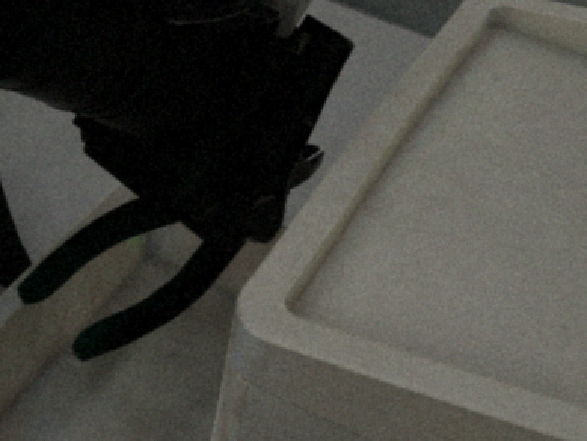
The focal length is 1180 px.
the surface at x=331, y=340 z distance from camera: 366 mm
the green handled cutting pliers at x=189, y=286 distance to camera: 533 mm
sensor-to-surface at x=504, y=118 distance: 504 mm
the surface at x=207, y=82 observed depth: 457 mm
distance the green handled cutting pliers at x=189, y=286 to the surface at x=331, y=340: 177 mm
the surface at x=215, y=142 observed depth: 471 mm
